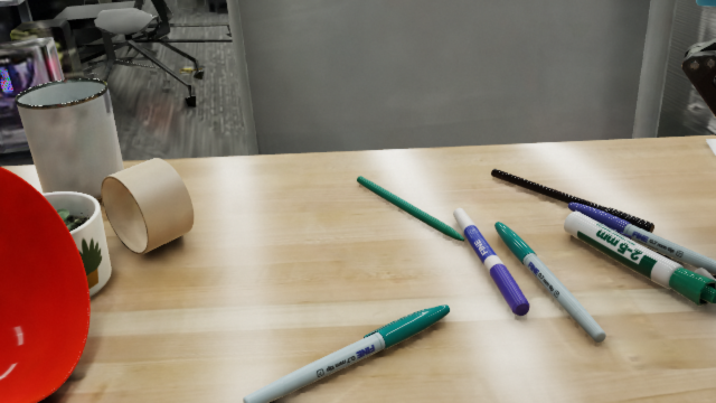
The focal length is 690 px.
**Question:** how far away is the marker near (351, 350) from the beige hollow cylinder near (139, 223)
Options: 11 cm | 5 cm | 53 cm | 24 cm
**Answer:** 24 cm

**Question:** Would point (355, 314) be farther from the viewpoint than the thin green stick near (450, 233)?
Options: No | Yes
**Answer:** No

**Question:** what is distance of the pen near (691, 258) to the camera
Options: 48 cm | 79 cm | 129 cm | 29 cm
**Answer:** 48 cm

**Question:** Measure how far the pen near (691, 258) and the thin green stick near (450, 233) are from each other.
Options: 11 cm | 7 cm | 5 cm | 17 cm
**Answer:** 17 cm

